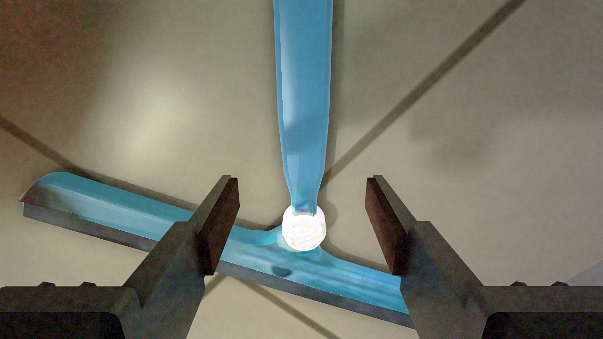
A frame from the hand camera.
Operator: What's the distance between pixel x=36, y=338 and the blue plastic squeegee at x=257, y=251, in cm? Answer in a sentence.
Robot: A straight line from pixel x=36, y=338 to the blue plastic squeegee at x=257, y=251 would be 15.8 cm long.
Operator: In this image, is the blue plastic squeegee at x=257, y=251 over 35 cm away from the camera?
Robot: no
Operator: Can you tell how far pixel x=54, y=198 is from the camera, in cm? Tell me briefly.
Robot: Pixel x=54, y=198 sits 18.5 cm from the camera.
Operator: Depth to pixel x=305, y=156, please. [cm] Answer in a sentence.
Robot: The estimated depth of pixel x=305, y=156 from the camera is 17.3 cm.
